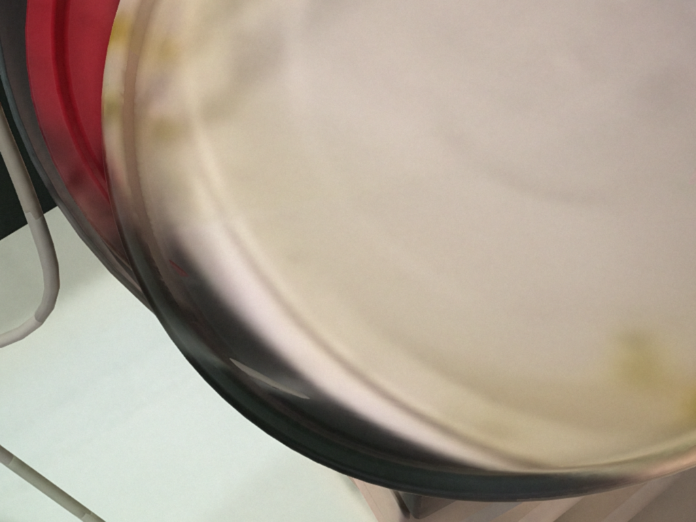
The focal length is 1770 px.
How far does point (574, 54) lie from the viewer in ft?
1.612

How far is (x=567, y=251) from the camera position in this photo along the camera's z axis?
0.468 meters

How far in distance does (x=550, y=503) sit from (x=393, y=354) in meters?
0.181

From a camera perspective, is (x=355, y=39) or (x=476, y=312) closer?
(x=476, y=312)

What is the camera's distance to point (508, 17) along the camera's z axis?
0.497m

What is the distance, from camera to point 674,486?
70.4cm

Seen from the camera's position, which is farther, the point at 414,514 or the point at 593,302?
the point at 414,514

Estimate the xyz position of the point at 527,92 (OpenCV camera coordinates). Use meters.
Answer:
(0.049, -0.046, 0.488)

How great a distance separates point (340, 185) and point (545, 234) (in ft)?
0.187

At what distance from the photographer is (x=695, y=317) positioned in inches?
18.03

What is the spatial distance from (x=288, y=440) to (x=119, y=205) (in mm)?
82

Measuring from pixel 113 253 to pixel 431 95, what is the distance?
101 mm

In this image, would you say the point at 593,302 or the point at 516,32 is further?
the point at 516,32

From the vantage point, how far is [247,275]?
472 millimetres

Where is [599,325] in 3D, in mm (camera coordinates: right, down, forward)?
(65, 17, 459)

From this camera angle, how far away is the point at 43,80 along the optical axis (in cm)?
49.6

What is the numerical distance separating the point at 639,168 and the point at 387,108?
0.233 ft

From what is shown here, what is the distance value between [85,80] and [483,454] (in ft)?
0.516

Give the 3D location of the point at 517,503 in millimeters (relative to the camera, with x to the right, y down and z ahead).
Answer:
(55, 79, 575)

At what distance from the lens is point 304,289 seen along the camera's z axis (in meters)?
0.469

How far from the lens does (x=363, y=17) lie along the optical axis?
1.641ft
